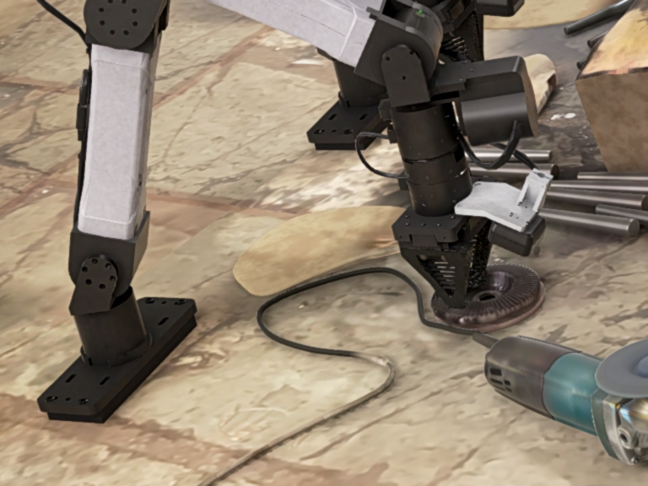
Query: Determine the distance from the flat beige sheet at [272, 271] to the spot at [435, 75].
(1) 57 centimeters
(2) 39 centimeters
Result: 2
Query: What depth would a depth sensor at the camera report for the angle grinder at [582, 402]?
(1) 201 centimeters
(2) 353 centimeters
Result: 1
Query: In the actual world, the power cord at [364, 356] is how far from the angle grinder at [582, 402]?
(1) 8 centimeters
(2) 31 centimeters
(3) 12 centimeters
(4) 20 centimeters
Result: 2
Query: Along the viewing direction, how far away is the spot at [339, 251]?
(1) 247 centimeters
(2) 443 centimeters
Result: 1
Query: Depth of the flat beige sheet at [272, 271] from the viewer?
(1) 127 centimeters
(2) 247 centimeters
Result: 2
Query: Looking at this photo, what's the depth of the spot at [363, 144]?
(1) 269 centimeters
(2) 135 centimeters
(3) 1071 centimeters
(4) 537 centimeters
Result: 1
